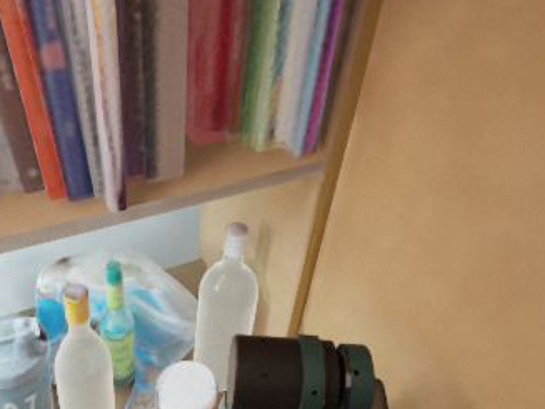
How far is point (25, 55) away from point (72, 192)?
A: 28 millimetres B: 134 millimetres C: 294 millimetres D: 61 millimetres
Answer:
B: 134 millimetres
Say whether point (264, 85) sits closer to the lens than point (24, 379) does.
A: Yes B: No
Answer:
A: Yes
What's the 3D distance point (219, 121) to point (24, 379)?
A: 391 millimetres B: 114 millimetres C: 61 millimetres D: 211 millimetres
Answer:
A: 391 millimetres
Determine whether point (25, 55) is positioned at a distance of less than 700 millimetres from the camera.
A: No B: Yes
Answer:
B: Yes
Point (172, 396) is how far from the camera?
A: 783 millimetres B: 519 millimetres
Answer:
A: 783 millimetres
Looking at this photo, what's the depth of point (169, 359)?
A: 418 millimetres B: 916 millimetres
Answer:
B: 916 millimetres
